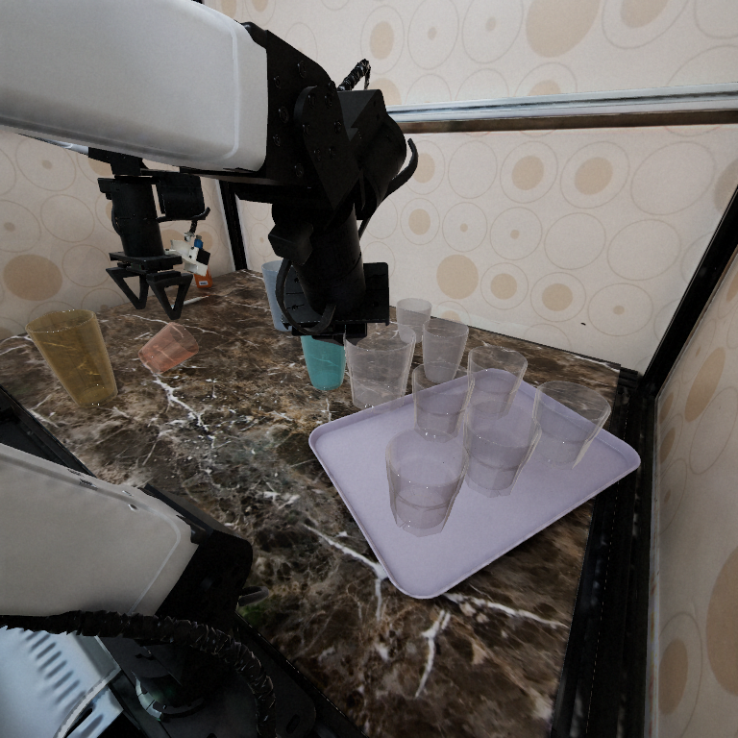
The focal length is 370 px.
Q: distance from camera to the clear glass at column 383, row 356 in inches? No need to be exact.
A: 15 in or so.
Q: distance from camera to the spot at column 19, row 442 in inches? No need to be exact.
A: 20 in or so.
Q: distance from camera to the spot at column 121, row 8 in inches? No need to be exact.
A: 5 in or so.
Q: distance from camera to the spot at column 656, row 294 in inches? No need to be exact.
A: 26 in or so.
